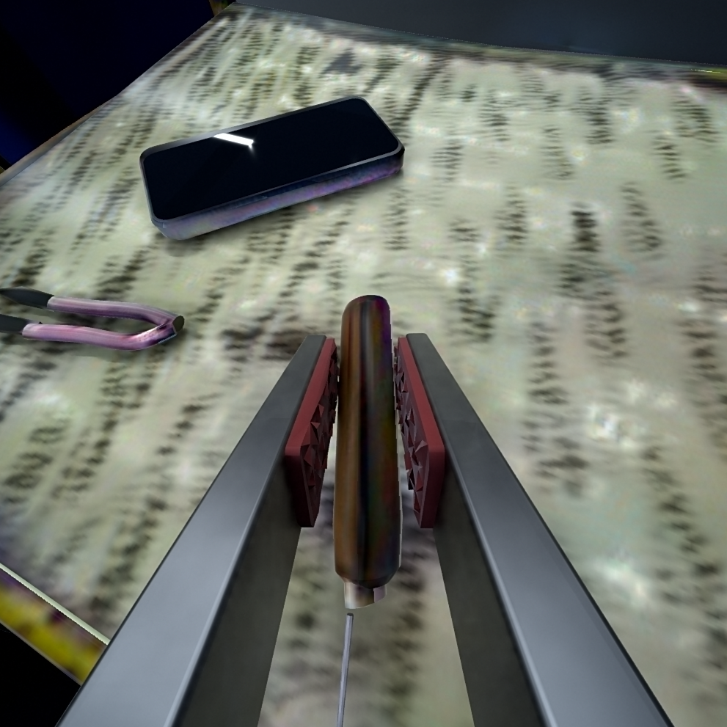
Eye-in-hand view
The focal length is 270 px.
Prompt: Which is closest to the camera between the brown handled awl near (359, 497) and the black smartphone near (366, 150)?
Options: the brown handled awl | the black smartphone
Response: the brown handled awl

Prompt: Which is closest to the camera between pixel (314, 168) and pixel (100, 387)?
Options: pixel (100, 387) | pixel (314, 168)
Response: pixel (100, 387)

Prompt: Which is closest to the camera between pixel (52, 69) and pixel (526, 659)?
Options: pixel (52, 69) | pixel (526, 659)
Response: pixel (526, 659)

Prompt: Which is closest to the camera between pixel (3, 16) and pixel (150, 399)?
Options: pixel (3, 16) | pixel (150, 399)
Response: pixel (150, 399)

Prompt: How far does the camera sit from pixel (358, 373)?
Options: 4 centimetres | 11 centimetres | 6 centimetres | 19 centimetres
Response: 6 centimetres

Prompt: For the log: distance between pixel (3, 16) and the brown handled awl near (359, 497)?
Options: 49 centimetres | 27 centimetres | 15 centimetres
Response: 49 centimetres

